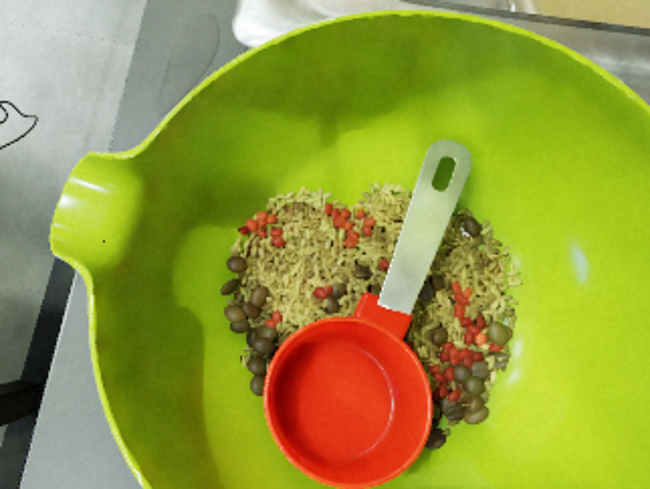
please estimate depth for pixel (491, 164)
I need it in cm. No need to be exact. about 22 cm
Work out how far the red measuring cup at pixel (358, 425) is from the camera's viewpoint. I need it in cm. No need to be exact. about 22 cm
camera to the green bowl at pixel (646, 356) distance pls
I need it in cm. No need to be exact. about 19 cm
